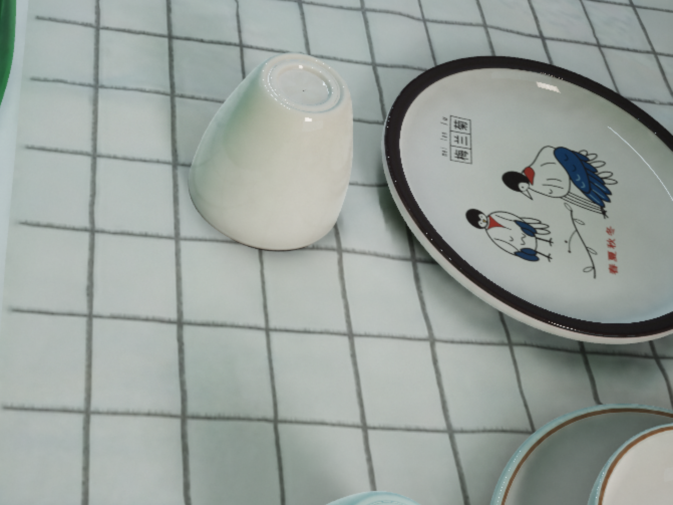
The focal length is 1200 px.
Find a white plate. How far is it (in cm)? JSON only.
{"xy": [586, 167], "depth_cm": 65.3}
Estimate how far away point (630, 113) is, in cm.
67.1
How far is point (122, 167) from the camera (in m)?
0.57
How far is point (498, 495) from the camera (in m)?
0.48
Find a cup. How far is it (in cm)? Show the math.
Location: (293, 172)
Edge pixels: (242, 244), (317, 58)
Size in the image = sqrt((317 - 242)^2 + (244 - 58)^2) = 201 px
True size: about 9.3 cm
Depth = focal length * true size / size in the image = 1200 * 9.3 / 201 = 55.5 cm
